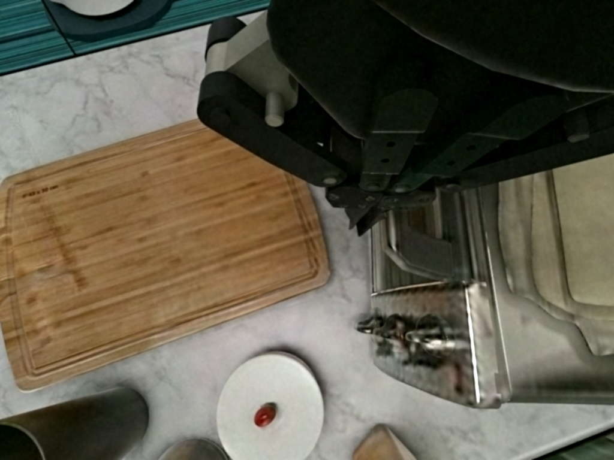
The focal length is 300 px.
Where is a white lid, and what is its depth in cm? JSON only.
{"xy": [276, 427], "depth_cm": 31.2}
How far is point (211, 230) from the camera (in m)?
0.411
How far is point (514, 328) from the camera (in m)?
0.201
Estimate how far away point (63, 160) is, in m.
0.439
